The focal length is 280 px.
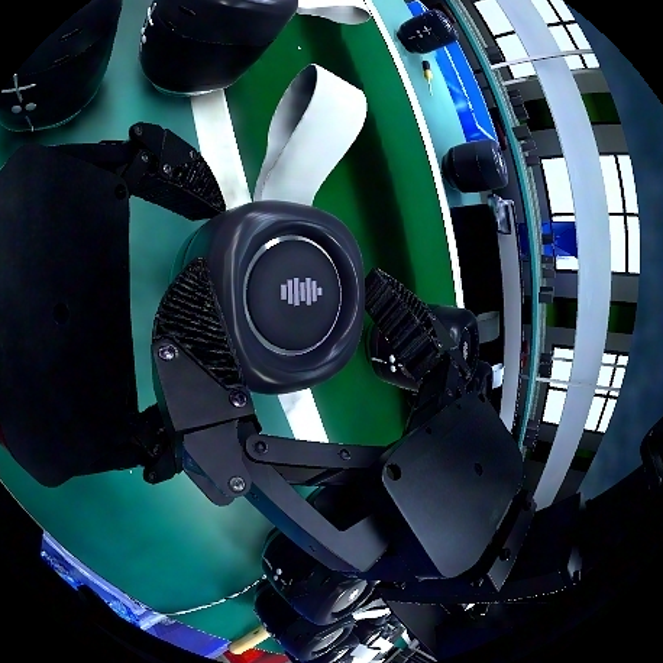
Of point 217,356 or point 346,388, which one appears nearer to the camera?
point 217,356

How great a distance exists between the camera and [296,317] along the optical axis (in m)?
0.144

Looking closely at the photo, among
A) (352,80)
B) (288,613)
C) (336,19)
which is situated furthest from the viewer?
(352,80)

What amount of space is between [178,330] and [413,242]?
0.458 metres

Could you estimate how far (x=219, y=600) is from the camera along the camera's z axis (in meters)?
0.250

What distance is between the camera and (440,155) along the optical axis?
0.529 metres

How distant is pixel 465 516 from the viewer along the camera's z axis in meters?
0.064

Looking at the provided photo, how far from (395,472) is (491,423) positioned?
0.201 ft

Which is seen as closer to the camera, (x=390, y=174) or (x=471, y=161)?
(x=390, y=174)

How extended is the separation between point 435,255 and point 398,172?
0.183m

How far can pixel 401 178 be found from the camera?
1.410 ft

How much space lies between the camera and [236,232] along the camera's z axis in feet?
0.368

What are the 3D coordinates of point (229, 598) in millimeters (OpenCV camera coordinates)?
(-148, 398, 253)

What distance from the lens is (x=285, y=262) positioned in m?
0.137

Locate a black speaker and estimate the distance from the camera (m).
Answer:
(275, 256), 0.134 m

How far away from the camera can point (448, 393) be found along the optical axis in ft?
0.404

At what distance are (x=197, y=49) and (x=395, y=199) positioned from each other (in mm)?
374

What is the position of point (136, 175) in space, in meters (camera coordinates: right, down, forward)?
(-0.073, -0.058, 0.074)
